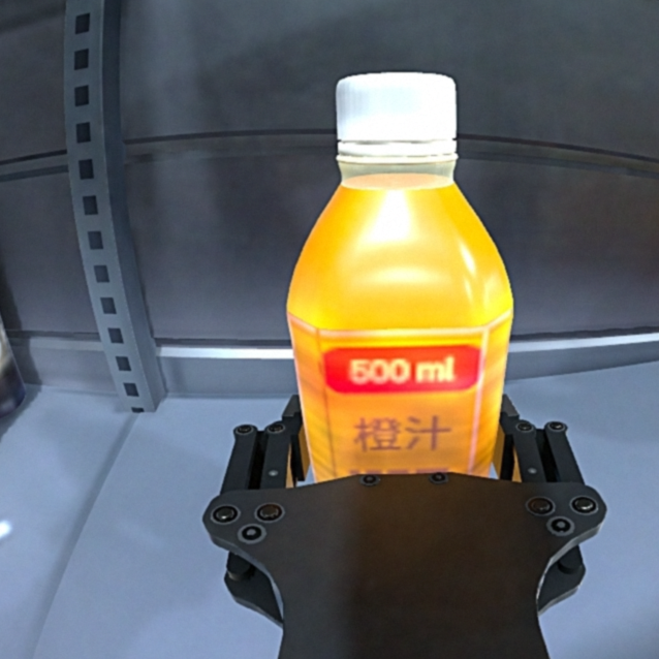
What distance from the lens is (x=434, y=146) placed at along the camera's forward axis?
0.312ft

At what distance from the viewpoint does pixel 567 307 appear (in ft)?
1.044

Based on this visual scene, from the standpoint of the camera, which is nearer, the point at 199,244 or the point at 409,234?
the point at 409,234

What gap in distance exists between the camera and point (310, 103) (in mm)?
251

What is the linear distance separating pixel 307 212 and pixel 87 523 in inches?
10.14

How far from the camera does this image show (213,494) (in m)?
0.263

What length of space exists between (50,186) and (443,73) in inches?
11.87

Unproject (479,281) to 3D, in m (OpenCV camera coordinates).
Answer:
(0.035, -0.011, 0.097)

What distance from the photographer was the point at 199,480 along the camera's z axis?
0.274m

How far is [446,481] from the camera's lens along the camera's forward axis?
0.316 feet

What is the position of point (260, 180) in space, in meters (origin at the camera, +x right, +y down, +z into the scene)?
(-0.048, -0.099, 0.276)

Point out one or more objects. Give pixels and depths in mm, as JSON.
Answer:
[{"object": "white capped juice bottle", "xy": [433, 356], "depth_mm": 103}]

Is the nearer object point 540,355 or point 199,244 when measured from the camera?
point 199,244

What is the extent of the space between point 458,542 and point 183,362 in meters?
0.308

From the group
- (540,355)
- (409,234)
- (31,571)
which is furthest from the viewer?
(540,355)

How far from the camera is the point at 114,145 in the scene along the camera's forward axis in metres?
0.253

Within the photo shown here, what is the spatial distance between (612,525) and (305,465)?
0.203 meters

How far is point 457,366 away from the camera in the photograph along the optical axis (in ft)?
0.340
